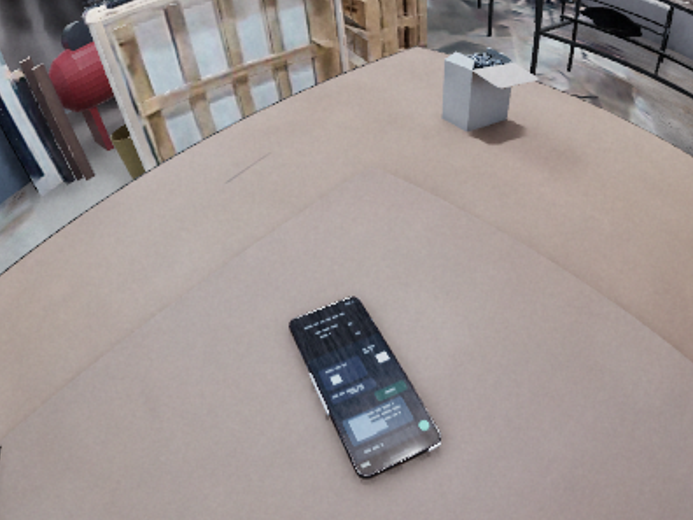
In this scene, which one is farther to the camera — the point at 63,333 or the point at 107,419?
the point at 63,333

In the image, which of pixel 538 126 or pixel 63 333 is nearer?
pixel 63 333

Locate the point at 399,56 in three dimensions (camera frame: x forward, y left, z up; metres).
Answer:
(1.005, -0.153, 0.538)

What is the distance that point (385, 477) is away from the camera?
0.964 ft

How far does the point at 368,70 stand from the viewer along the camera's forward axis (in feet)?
3.045

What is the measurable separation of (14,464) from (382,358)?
39.5cm

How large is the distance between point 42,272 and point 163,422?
0.361 metres

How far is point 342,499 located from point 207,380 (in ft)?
0.555

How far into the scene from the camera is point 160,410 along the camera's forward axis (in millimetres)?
337

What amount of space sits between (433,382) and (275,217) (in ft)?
0.987

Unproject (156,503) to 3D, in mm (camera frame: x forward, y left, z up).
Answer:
(274, 155, -201)

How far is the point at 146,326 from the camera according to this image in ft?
1.342

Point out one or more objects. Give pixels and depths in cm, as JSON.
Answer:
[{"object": "black smartphone", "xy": [382, 401], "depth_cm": 33.2}]

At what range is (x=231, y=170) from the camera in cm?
63.3

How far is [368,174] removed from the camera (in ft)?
1.927

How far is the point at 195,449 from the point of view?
31.1 cm

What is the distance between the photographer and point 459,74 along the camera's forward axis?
0.636 metres

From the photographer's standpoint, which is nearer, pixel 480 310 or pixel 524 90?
pixel 480 310
